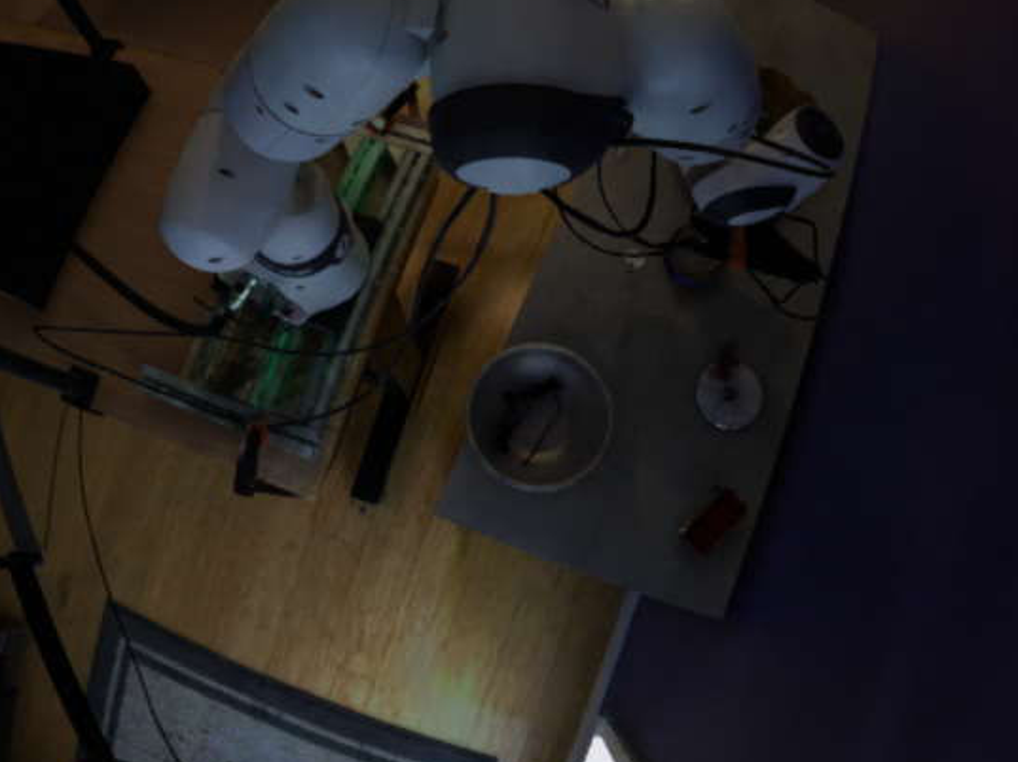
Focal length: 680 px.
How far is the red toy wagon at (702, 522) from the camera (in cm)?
95.8
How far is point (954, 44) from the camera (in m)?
0.860
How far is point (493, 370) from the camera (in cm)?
91.1
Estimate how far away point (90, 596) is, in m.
1.415
